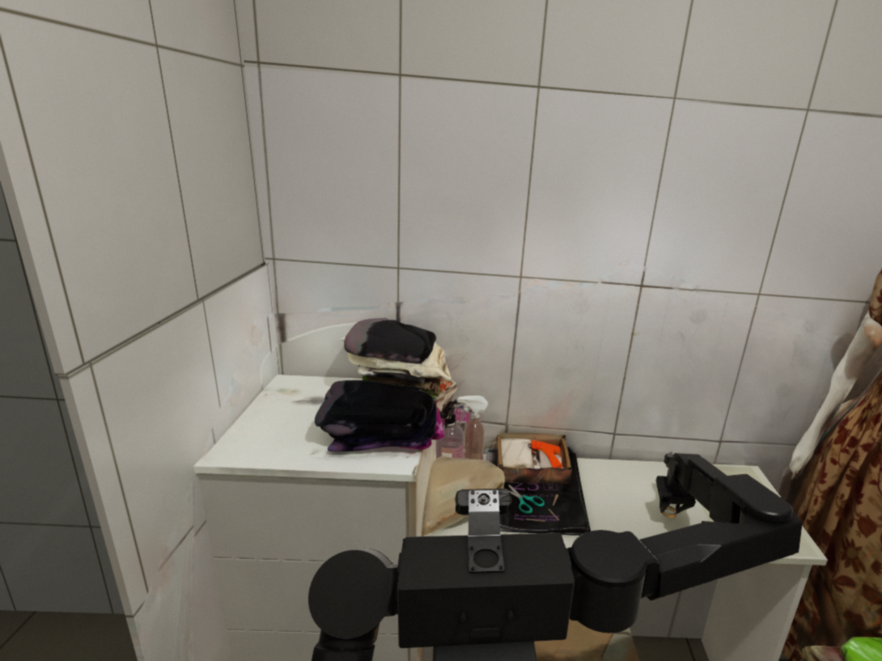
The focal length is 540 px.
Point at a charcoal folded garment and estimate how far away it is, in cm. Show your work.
Location: (387, 346)
Endpoints: (347, 333), (433, 345)
Span in the image = √((433 - 347)² + (345 - 333)²) = 87 px
Actual span ≈ 22.4 cm
Depth = focal length · actual span / span in the image = 540 · 22.4 / 87 = 139.0 cm
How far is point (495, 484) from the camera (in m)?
1.354
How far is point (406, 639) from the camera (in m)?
0.807
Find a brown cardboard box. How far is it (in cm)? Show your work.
Location: (509, 472)
Endpoints: (497, 458), (569, 458)
Span in the image = 569 - 497 = 72 px
Actual span ≈ 20.9 cm
Depth = focal length · actual span / span in the image = 540 · 20.9 / 72 = 156.8 cm
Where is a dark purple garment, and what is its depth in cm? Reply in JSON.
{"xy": [407, 442], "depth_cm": 122.7}
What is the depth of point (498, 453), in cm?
155.7
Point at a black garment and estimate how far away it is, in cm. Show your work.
Location: (366, 396)
Endpoints: (321, 404), (422, 404)
Span in the image = 422 - 321 = 101 px
Actual span ≈ 23.3 cm
Depth = focal length · actual span / span in the image = 540 · 23.3 / 101 = 124.6 cm
